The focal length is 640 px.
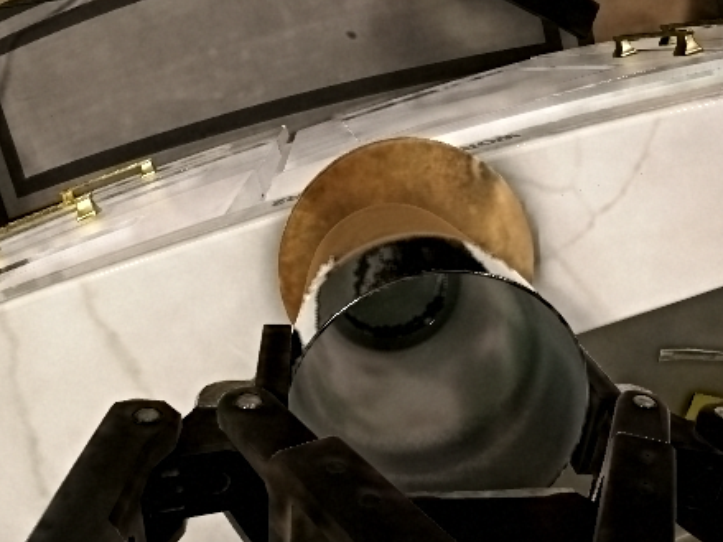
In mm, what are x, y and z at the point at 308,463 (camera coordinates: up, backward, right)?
(-28, -91, -8)

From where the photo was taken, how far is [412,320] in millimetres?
230

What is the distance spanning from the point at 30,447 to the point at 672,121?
0.314 m

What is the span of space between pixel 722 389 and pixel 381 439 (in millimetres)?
522

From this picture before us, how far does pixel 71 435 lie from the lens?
0.258 m

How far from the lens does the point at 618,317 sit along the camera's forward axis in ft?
0.852

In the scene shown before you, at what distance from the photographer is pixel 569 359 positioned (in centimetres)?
14.2

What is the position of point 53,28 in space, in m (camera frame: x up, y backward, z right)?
(0.456, -1.030, -0.557)

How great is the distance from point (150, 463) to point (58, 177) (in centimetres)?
116.4

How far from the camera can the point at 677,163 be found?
0.795 feet

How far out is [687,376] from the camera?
54.9 cm

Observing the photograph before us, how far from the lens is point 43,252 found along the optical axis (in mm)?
415

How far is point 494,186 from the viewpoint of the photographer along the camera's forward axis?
230mm

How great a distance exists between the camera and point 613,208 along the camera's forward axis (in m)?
0.246

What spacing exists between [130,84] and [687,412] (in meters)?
1.012

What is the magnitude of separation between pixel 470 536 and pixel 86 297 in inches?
7.88

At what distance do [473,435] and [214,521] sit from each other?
0.157 meters

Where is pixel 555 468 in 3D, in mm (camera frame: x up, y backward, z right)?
(-46, -142, 46)
